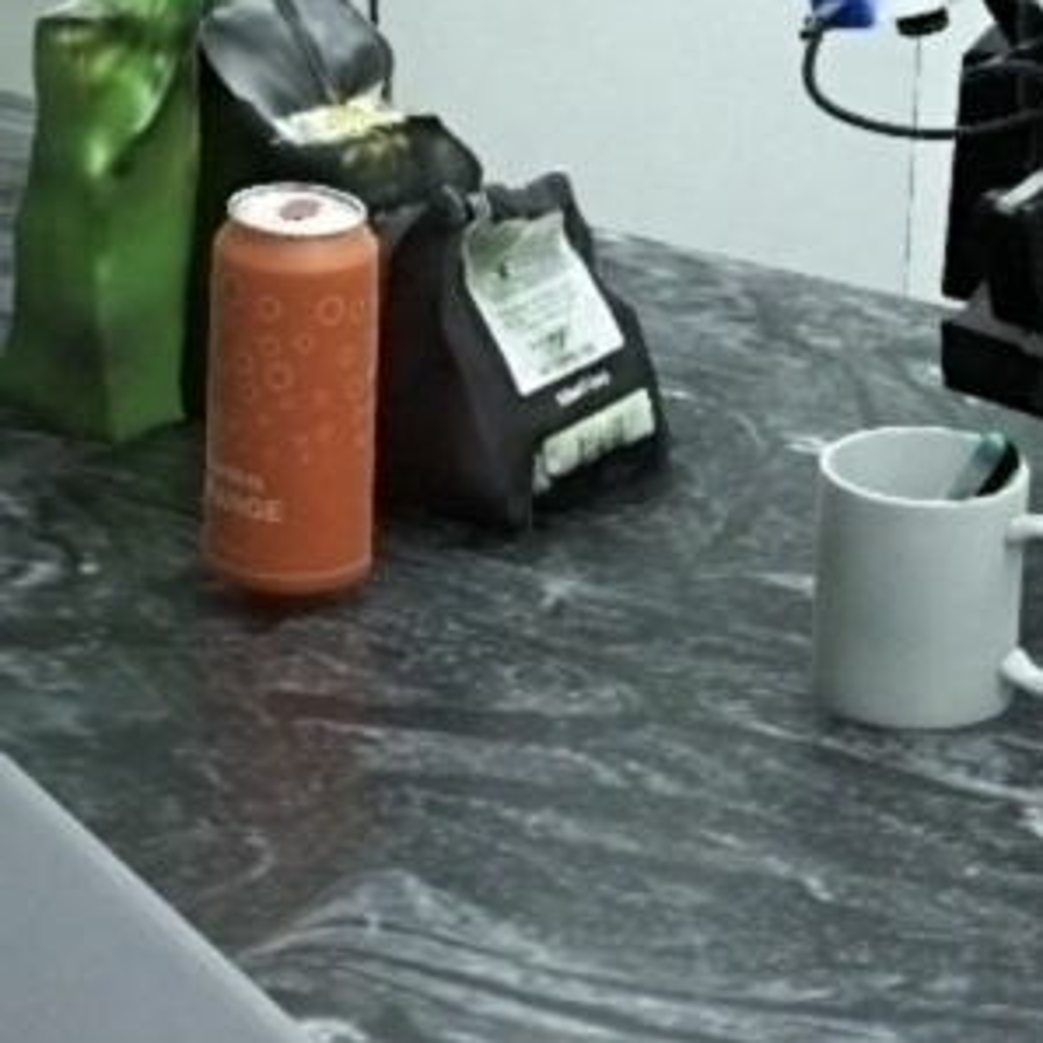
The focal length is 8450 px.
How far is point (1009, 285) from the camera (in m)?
3.42
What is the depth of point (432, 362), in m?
3.42
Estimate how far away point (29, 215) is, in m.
3.47
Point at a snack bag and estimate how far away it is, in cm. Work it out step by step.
Position in the image: (85, 341)
Opposite edges: (24, 192), (191, 213)
Span in the image = √((191 - 24)² + (213 - 192)²) = 168 px
Actual span ≈ 7.3 cm
Depth = focal length × actual span / span in the image = 8450 × 7.3 / 168 = 367.2 cm
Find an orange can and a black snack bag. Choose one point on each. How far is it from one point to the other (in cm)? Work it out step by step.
Orange can: pixel (274, 453), depth ≈ 332.0 cm
Black snack bag: pixel (512, 365), depth ≈ 343.7 cm
Gap across the image ≈ 9.2 cm
Depth gap = 343.7 - 332.0 = 11.7 cm
Total distance = √(gap across the image² + depth gap²) = √(9.2² + 11.7²) = 14.9 cm
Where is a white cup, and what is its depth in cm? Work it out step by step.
Position in the image: (890, 600)
Opposite edges: (959, 727), (971, 434)
Span in the image = √((971 - 959)² + (727 - 434)²) = 293 px
Actual span ≈ 11.8 cm
Depth = focal length × actual span / span in the image = 8450 × 11.8 / 293 = 340.3 cm
